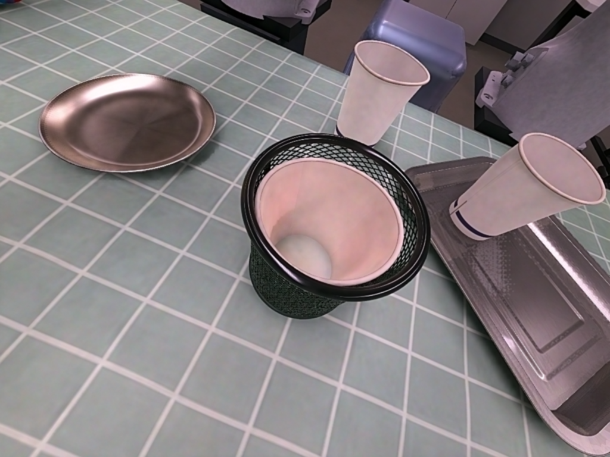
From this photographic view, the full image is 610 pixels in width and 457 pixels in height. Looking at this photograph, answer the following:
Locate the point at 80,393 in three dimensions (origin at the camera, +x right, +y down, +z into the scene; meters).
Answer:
(-0.126, 0.093, 0.126)

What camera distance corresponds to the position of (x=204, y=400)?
0.442ft

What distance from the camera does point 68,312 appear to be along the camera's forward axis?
0.141 m

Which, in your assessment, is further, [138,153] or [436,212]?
[436,212]

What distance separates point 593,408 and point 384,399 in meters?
0.167

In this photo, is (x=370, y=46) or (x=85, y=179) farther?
(x=370, y=46)

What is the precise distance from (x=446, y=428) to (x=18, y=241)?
32.0 centimetres

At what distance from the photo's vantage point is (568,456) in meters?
0.162

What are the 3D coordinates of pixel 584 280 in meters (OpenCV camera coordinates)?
(0.298, 0.056, 0.239)

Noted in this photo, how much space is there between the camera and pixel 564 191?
0.198m

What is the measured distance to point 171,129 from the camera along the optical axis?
22.5 centimetres

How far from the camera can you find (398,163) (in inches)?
10.85

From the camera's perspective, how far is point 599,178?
181 mm

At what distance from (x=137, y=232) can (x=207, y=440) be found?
14.5 cm

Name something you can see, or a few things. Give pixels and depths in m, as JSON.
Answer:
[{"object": "silver metal saucer", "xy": [164, 137], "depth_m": 0.218}, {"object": "white paper cup", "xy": [386, 94], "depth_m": 0.203}, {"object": "black mesh cup", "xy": [386, 282], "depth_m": 0.091}]

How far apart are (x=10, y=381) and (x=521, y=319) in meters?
0.369

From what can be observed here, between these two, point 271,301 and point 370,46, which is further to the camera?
point 370,46

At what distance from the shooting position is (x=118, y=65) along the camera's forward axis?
0.255 m
